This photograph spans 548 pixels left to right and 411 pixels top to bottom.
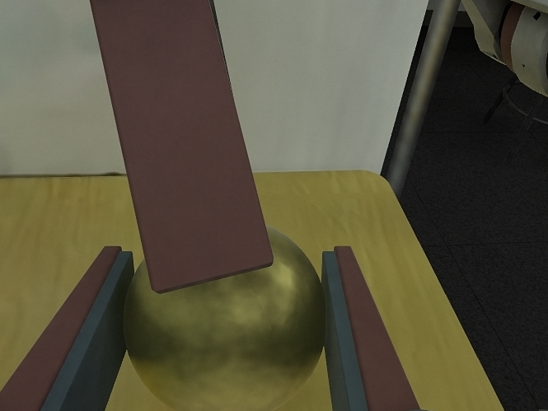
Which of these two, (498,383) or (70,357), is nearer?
(70,357)

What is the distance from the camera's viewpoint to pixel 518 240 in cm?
177.9

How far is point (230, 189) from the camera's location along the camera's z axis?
102 mm

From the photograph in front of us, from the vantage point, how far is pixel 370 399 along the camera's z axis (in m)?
0.099

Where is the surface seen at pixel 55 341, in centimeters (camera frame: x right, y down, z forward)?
(-4.1, 2.6, 11.3)

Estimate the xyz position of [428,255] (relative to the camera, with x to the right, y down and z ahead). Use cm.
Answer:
(43.4, 14.2, 168.4)

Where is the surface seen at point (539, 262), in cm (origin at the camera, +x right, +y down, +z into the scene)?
(76.0, 16.3, 171.4)

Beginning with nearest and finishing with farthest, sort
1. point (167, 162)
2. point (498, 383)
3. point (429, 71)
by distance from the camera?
point (167, 162) < point (429, 71) < point (498, 383)

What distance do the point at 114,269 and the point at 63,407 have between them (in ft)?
0.145

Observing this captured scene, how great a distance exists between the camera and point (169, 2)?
0.108 m

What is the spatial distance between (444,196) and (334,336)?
1.871 metres

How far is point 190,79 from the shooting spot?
106 mm

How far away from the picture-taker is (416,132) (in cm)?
69.8

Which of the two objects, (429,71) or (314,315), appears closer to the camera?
(314,315)

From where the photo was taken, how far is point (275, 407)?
134 millimetres

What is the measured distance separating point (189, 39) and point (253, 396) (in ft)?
0.241

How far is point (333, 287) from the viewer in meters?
0.133

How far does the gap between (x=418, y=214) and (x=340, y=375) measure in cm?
176.7

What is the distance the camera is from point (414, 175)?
1.986m

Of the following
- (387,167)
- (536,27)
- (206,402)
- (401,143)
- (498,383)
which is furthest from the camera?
(387,167)

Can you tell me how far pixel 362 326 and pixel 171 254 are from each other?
0.136 feet

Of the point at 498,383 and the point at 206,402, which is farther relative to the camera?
the point at 498,383

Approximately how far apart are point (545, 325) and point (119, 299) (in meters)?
1.594
